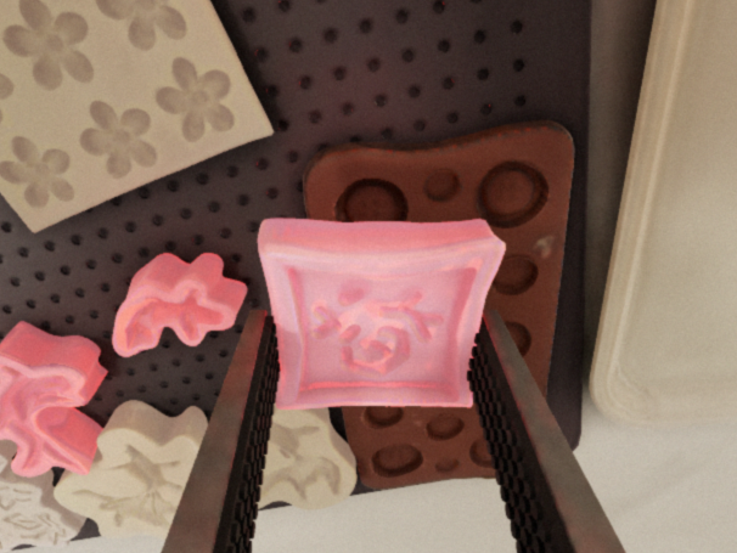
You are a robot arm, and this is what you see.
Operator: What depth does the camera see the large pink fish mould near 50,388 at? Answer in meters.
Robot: 0.219 m
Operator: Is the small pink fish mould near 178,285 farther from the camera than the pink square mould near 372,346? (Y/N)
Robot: Y
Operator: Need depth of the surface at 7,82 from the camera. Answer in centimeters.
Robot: 15.6 cm
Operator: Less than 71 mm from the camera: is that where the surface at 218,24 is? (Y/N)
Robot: N
